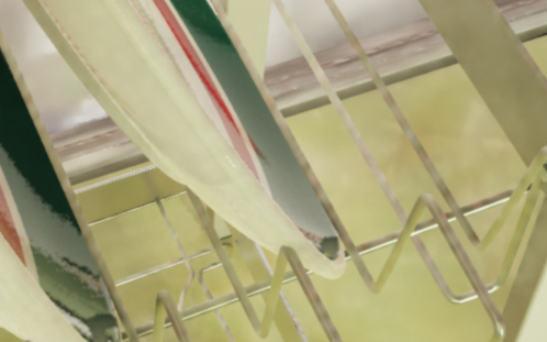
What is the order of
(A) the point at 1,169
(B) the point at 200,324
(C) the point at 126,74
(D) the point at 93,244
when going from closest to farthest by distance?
(C) the point at 126,74 → (D) the point at 93,244 → (A) the point at 1,169 → (B) the point at 200,324

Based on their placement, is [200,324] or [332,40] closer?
[200,324]

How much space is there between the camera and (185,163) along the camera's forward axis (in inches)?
10.40

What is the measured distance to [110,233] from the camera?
2.374ft

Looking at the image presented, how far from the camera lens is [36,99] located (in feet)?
2.424

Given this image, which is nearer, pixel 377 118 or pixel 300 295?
pixel 300 295

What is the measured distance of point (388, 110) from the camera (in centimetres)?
77.5

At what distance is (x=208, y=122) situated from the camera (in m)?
0.248

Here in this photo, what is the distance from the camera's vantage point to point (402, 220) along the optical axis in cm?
40.7

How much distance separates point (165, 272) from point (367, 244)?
1.238ft

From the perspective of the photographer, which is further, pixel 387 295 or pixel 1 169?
pixel 387 295

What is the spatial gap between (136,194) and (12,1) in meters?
0.108

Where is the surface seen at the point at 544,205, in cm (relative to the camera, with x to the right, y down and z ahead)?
(6.8, 0.8, 36.0)

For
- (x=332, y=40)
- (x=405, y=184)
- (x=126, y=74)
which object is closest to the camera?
(x=126, y=74)

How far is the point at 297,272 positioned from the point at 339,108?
0.525 feet

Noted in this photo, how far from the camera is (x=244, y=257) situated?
2.194ft

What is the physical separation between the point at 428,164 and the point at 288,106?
1.404ft

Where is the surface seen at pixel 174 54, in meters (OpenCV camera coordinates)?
(-0.026, -0.031, 0.380)

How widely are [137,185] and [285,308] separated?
95 mm

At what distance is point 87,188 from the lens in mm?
654

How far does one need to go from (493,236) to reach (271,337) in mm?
373

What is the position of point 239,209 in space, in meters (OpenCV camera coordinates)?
(-0.006, 0.007, 0.269)

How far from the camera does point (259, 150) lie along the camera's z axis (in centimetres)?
37.5
